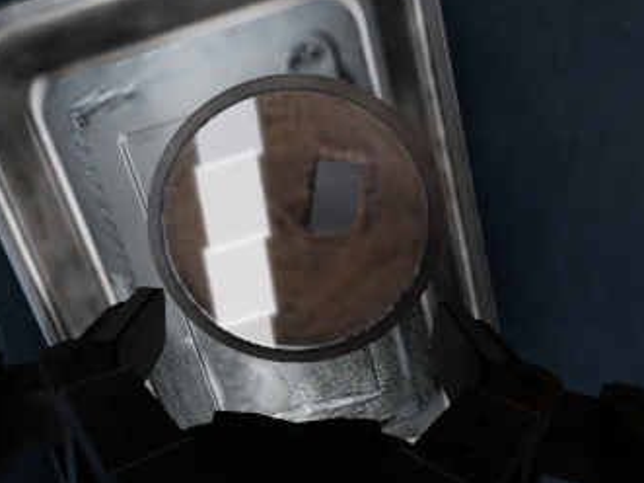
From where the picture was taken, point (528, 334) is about 8.6in away.
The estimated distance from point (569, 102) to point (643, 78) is 1.1in.
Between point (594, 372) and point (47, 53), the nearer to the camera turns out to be point (47, 53).
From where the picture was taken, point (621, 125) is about 7.6in away.
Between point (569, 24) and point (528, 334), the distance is 5.1in.
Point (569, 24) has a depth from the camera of 7.1in.
